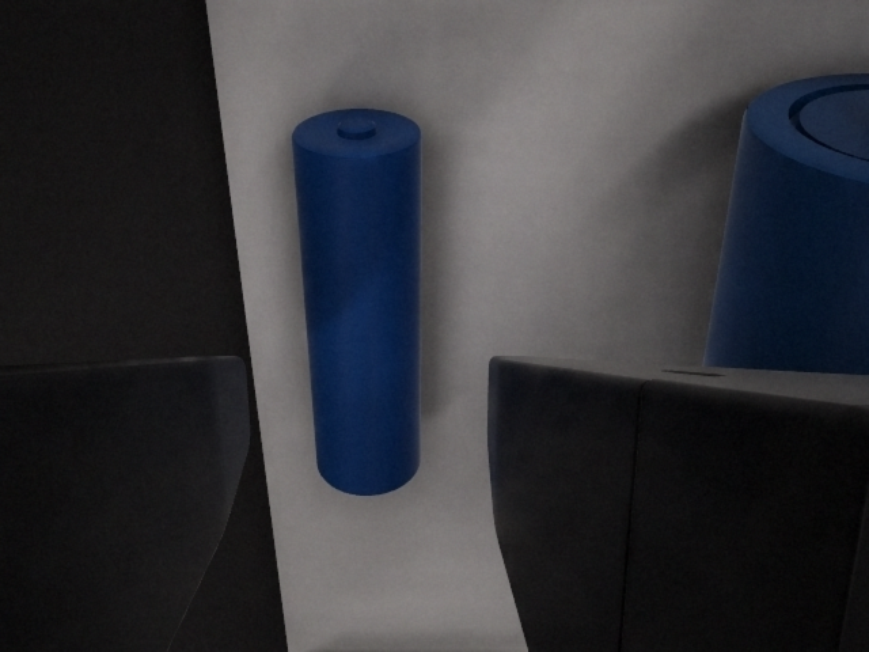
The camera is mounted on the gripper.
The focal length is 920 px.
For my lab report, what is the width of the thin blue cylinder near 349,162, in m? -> That'd be about 0.014 metres.
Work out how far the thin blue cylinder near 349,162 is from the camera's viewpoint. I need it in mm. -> Roughly 98 millimetres from the viewpoint.
